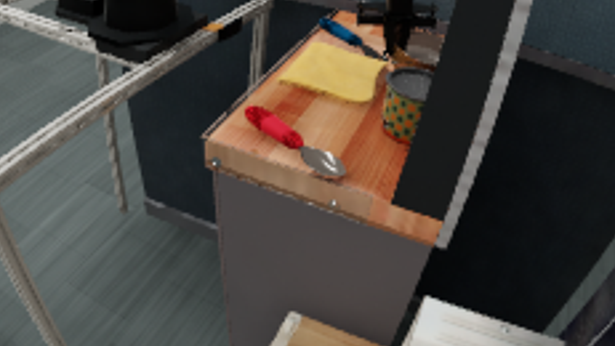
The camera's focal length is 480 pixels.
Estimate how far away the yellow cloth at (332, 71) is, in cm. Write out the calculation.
Real size ≈ 10.8 cm
Opposite edges: (294, 61), (374, 83)
Apparent size = sqrt((374 - 294)^2 + (83 - 61)^2) = 83 px
Distance from the camera = focal length * real size / apparent size = 480 * 10.8 / 83 = 62.5 cm
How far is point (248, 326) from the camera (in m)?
0.705
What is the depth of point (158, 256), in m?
1.290
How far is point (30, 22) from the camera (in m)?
0.655
